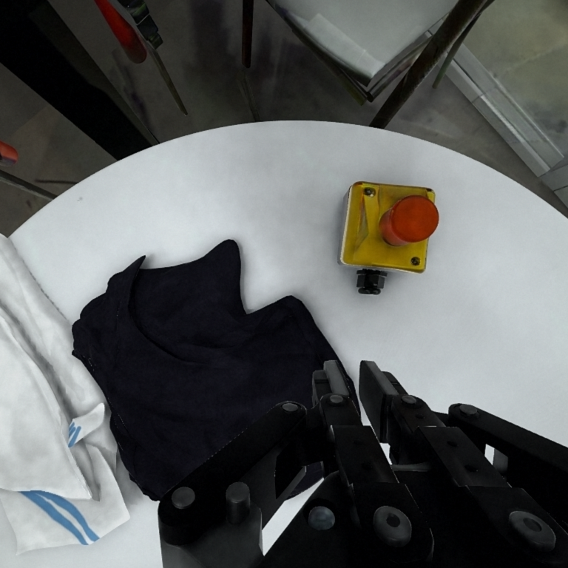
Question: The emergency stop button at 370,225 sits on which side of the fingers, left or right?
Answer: right

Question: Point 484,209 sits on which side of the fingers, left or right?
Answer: right

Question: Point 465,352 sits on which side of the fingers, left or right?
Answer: right

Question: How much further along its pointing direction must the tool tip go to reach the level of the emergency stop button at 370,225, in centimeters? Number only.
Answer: 13.0

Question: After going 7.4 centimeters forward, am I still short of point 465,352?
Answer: Yes

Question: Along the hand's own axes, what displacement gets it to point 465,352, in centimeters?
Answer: 16.4 to the right, 5.0 down, 17.0 forward

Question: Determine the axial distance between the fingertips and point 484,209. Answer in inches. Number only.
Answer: 7.8

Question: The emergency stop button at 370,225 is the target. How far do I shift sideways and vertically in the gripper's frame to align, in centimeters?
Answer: 4.5 to the right, 8.3 up

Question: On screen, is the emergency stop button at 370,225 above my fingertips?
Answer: Yes

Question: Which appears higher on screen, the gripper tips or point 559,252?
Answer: Point 559,252

